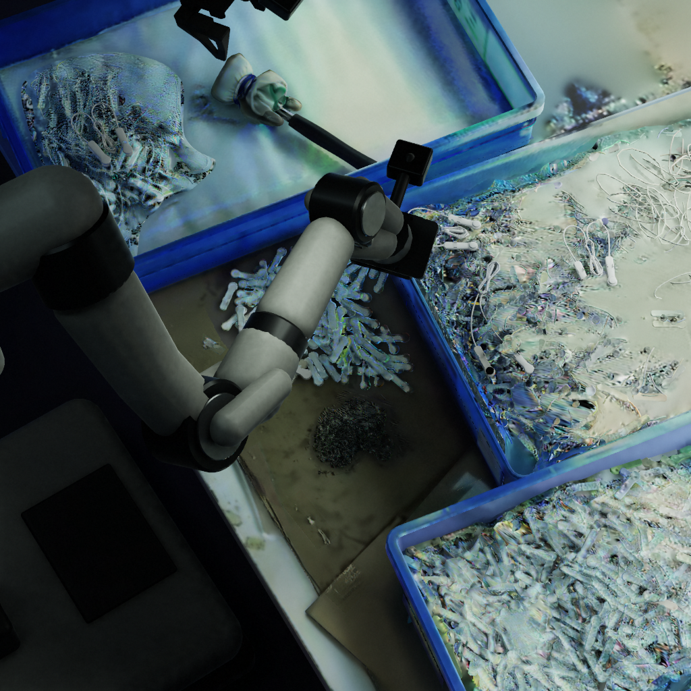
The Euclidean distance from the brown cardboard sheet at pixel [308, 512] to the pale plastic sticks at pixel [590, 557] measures 1ft.
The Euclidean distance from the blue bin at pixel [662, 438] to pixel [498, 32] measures 2ft.
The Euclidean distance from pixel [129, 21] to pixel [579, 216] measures 2ft.
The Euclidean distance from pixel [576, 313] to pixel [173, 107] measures 2ft.
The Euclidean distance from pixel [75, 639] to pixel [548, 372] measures 3ft.
